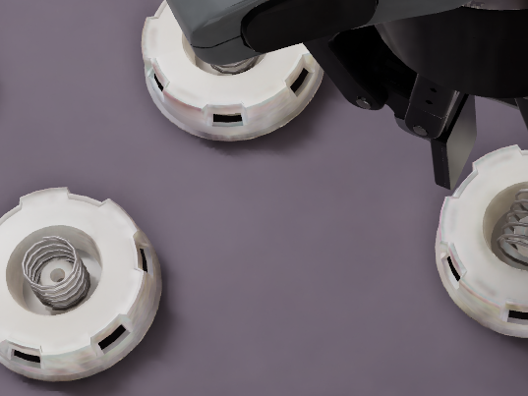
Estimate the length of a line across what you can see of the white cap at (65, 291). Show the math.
Physical span ≈ 6.3 cm
Endpoints: (4, 214), (119, 359)
Span in the image = √((119 − 4)² + (359 − 214)²) = 185 px
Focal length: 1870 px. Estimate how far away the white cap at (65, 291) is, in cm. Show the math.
Depth = focal length × physical span / span in the image = 1870 × 6.3 / 185 = 63.7 cm
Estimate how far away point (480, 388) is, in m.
0.616
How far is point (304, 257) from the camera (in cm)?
64.1
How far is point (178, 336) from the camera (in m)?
0.631
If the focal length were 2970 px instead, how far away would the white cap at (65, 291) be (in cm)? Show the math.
Depth = focal length × physical span / span in the image = 2970 × 6.3 / 185 = 101.1 cm
